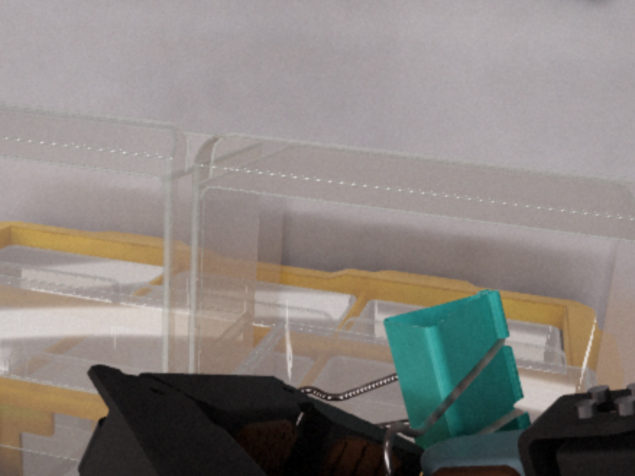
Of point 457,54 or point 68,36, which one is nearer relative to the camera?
point 457,54

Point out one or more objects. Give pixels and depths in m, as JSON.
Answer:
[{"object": "green binder clip", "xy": [439, 369], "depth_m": 0.170}]

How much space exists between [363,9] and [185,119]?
0.133 m

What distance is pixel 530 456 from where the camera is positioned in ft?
0.445

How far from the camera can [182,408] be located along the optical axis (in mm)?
117

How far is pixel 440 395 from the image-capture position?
0.562 feet

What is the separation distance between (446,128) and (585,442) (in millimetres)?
361

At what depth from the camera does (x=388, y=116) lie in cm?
48.4

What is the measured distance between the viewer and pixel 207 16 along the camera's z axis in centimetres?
49.9

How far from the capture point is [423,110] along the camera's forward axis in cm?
47.8

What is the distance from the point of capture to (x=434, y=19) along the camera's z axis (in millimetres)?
463

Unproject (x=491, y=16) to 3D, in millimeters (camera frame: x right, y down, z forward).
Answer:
(99, -126, 455)

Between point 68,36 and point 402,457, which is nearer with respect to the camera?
point 402,457

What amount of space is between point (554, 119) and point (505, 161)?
37 mm

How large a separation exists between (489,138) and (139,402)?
0.391 metres

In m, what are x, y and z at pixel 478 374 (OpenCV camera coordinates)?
(0.035, 0.030, 0.176)

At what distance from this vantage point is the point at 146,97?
522 mm

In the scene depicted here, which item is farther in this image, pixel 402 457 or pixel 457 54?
pixel 457 54
